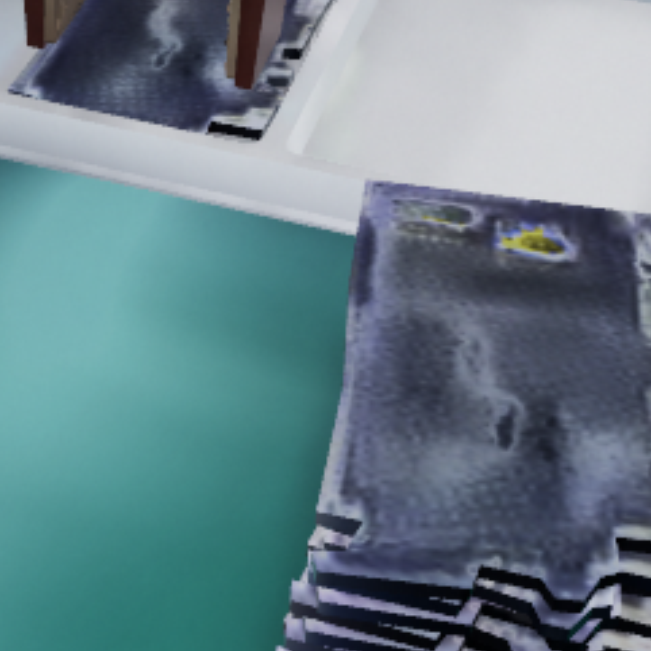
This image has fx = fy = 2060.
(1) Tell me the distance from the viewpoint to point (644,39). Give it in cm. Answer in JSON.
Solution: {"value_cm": 45.8}
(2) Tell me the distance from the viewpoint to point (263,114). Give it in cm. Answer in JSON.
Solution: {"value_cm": 41.4}
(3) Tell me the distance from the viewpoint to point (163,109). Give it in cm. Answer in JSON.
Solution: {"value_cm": 41.2}
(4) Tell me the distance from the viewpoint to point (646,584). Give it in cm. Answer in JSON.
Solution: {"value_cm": 28.9}
